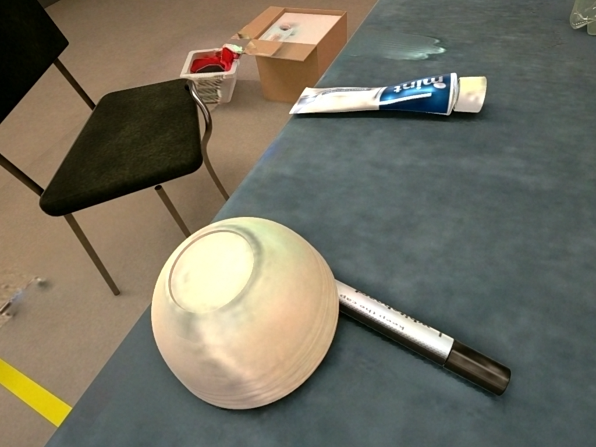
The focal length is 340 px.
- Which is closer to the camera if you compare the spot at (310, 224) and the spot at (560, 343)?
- The spot at (560, 343)
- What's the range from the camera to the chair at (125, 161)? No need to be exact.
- 39 inches
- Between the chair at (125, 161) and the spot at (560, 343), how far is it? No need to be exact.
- 41 inches
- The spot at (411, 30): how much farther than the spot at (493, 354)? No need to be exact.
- 10 inches
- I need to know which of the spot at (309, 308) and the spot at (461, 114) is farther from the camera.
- The spot at (461, 114)
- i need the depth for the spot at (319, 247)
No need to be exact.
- 10 inches
